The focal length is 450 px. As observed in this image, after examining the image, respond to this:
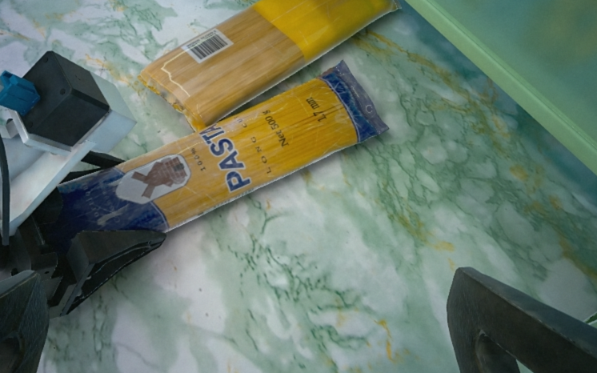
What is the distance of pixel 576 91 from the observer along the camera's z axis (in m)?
0.261

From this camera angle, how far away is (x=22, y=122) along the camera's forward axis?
198 mm

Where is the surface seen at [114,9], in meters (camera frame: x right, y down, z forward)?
(-0.190, -0.182, 0.449)

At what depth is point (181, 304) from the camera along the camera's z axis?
30.0cm

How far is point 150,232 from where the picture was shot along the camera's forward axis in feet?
0.974

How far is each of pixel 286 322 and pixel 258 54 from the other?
22.2 centimetres

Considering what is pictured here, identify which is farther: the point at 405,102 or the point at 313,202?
the point at 405,102

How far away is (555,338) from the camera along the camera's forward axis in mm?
71

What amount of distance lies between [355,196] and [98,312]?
0.673ft

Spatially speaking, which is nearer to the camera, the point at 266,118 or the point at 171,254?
the point at 171,254

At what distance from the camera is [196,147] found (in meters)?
0.325

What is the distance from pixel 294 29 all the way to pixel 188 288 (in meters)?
0.245

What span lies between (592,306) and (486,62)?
19.2cm

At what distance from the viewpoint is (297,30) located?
406 millimetres

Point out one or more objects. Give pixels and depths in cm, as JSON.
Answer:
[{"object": "yellow pasta bag", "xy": [317, 21], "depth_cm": 41.6}]

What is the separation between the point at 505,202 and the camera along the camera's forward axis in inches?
14.63

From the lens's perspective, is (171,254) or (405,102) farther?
(405,102)

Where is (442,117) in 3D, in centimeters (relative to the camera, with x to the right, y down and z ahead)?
(12.7, -6.2, 41.3)
